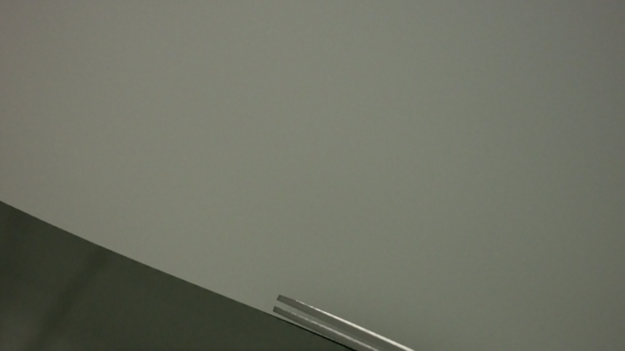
Pixel <488, 197> appears at a camera distance of 36.4 cm.
The estimated distance from pixel <592, 73> to pixel <281, 264> is 26.2 cm.
Measured from the camera, pixel <307, 175> is 40.4 cm away.
Pixel <325, 21> lies at a distance from pixel <488, 197> of about 13.7 cm.
